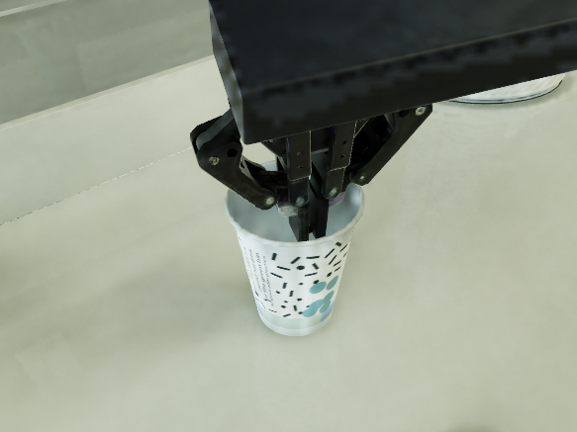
The camera is separated from point (x=314, y=189) by 28.5cm.
The front-to-back separation from point (x=368, y=36) back to point (x=472, y=244) is 31.5cm.
The camera sees point (x=530, y=34) at a depth of 12.1cm.
Of the two, point (x=567, y=221) and point (x=496, y=342), the farther is point (x=567, y=221).
